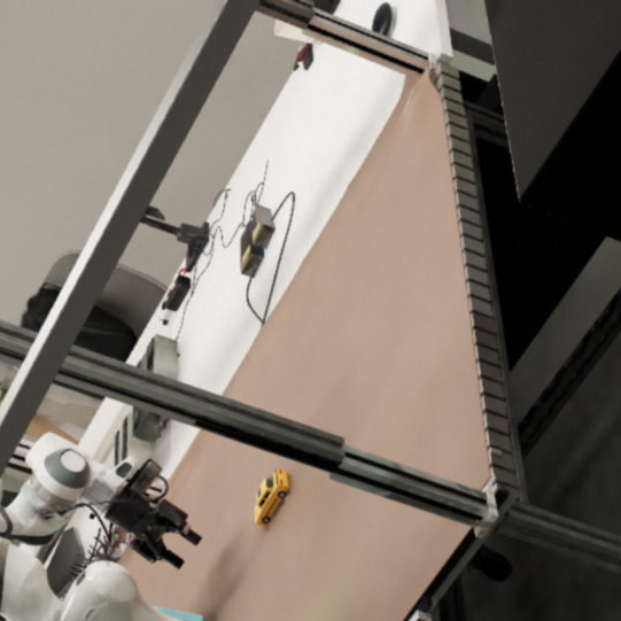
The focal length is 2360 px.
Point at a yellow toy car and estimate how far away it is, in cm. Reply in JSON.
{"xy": [269, 487], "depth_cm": 433.4}
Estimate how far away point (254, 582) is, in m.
4.354
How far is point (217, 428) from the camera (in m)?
3.343
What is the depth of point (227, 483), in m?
4.688
